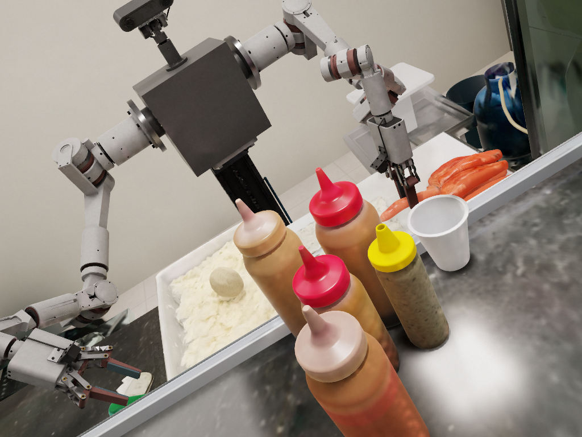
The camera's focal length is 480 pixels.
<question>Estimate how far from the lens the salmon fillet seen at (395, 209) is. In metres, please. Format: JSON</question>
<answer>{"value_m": 1.032}</answer>
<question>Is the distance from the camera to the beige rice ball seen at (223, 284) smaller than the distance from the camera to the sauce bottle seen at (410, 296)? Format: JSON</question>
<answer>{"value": false}</answer>
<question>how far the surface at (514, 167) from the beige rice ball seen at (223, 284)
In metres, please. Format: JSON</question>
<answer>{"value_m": 2.018}</answer>
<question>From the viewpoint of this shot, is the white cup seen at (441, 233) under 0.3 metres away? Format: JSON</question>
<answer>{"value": false}</answer>
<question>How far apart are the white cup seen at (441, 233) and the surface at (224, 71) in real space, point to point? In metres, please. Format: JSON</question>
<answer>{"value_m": 0.942}</answer>
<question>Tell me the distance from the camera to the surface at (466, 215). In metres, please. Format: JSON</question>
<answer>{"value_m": 0.550}</answer>
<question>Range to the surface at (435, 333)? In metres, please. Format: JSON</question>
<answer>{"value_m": 0.516}</answer>
